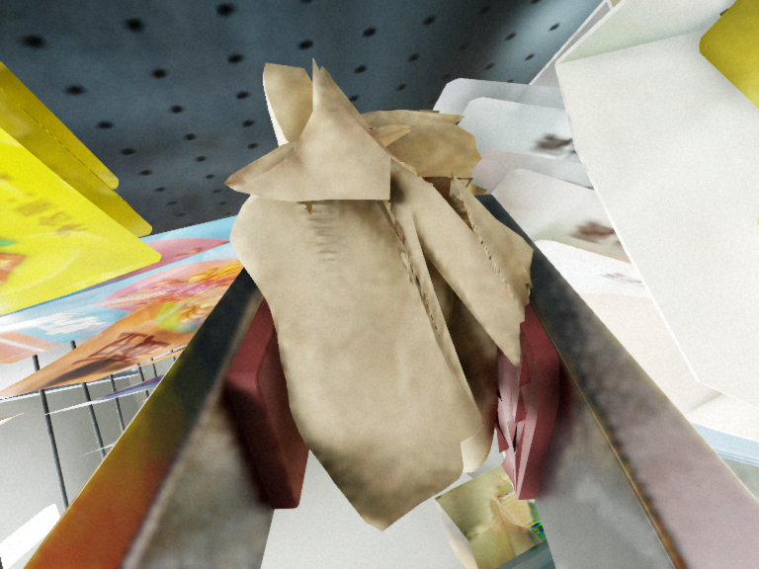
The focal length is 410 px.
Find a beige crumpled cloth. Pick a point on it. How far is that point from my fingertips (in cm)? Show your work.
Where the fingertips would meet: pixel (391, 259), depth ≈ 8.0 cm
Beige crumpled cloth: pixel (392, 429), depth ≈ 3.9 cm
Forward = object depth − fingertip depth = 3.9 − 8.0 = -4.1 cm
Right of the fingertips ≈ -0.1 cm
Down from the fingertips ≈ 1.8 cm
Straight-line distance = √(forward² + right² + down²) = √((-4.1)² + (-0.1)² + 1.8²) = 4.5 cm
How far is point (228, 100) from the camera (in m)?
0.19
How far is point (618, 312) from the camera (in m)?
0.20
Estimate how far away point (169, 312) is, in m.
0.34
